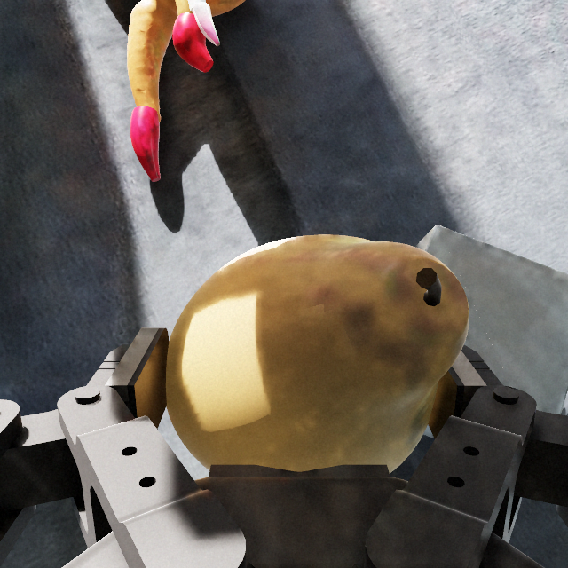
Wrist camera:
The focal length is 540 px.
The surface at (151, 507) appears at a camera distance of 75 millimetres.
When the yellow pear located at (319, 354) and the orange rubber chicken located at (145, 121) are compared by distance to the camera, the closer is the yellow pear.
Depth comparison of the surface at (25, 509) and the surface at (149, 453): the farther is the surface at (25, 509).
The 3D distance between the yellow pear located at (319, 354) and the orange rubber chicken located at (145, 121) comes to 215 millimetres.
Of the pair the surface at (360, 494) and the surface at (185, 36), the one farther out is the surface at (185, 36).
